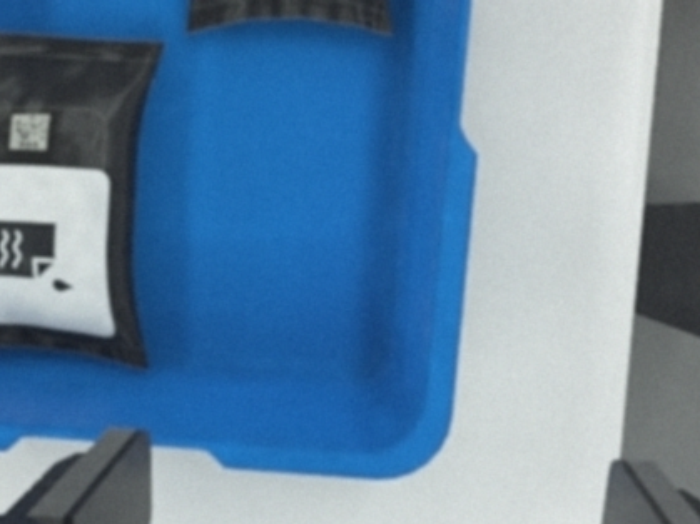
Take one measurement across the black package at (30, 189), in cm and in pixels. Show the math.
Physical size ~ 12.5 cm
Endpoints: (22, 346), (38, 35)
Size in the image = sqrt((38 - 22)**2 + (346 - 35)**2) = 311 px
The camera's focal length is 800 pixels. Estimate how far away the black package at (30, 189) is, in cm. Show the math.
Depth = focal length * physical size / size in the image = 800 * 12.5 / 311 = 32.2 cm
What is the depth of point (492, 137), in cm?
34.2
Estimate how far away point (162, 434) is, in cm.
28.8
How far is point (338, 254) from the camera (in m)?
0.345
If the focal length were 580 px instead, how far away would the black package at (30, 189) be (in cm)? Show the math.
Depth = focal length * physical size / size in the image = 580 * 12.5 / 311 = 23.3 cm
